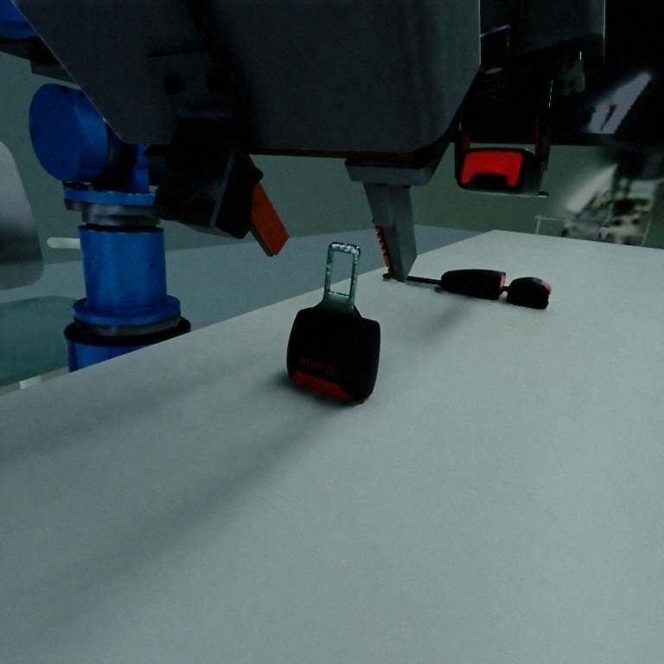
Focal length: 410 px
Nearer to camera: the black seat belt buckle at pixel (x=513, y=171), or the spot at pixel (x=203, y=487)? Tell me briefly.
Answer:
That's the spot at pixel (x=203, y=487).
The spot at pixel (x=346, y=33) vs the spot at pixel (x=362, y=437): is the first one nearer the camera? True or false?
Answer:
True.
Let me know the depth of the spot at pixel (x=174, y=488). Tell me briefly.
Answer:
16.3 cm.
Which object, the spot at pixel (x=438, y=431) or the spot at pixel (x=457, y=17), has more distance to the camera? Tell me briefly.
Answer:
The spot at pixel (x=438, y=431).
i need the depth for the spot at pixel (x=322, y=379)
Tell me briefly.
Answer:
Around 23.6 cm.
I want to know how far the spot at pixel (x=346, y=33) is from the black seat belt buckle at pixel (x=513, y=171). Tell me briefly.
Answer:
roughly 26.0 cm
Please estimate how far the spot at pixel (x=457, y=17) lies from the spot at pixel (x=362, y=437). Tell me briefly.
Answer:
About 16.8 cm apart.
